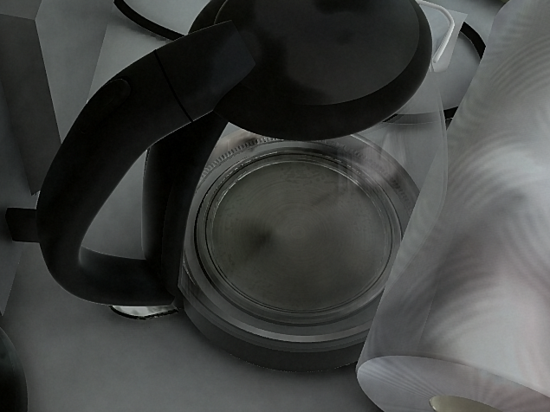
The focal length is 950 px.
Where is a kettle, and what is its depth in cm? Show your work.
Pixel: (236, 239)
Opposite edges: (103, 84), (436, 221)
Span in the image = √((436 − 103)² + (221 − 84)²) = 360 px
Real span ≈ 17.7 cm
Distance from the camera = focal length × real span ÷ span in the image = 950 × 17.7 ÷ 360 = 46.7 cm
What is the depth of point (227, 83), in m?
0.415
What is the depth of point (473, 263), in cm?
44.1
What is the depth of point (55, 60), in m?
0.517
